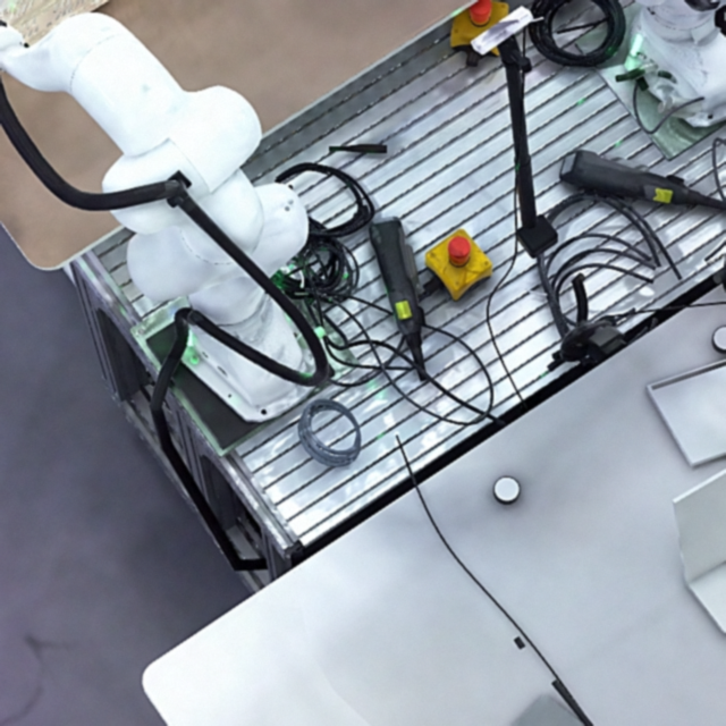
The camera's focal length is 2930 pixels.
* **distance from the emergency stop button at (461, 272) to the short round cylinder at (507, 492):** 1.3 ft
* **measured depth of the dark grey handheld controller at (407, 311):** 14.3 ft
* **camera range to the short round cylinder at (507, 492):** 13.6 ft
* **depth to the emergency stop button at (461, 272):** 14.3 ft
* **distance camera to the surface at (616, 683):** 13.4 ft
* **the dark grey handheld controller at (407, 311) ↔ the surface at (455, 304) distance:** 0.3 ft
